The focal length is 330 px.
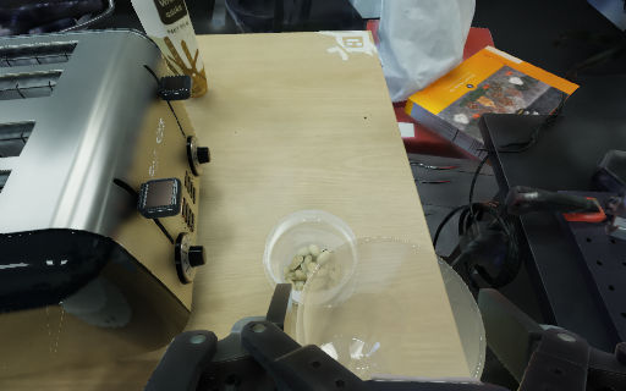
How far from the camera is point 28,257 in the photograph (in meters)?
0.18

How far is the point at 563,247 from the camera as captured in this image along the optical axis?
1.147 ft

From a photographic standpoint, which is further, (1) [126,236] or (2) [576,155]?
(2) [576,155]

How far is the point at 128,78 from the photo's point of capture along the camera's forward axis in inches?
11.15

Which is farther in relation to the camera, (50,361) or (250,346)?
(50,361)

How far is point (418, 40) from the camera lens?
750 millimetres

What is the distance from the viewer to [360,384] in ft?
0.26

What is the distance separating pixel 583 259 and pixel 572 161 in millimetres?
151

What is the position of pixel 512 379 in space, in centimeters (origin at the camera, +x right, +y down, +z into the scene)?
(38.6, 35.5, 63.0)

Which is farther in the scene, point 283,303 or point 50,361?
point 50,361

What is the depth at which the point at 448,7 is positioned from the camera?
74.2 cm

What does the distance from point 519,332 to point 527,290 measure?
48.10 inches

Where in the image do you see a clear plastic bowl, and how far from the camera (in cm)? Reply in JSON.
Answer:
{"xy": [311, 225], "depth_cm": 34.4}

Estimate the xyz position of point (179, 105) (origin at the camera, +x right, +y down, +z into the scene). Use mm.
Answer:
(-155, -104, 377)

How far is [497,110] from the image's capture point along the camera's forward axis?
74.4 cm

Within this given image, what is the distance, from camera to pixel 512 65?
851 millimetres

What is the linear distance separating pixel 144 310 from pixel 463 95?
30.97 inches

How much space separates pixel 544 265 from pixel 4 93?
1.779 ft
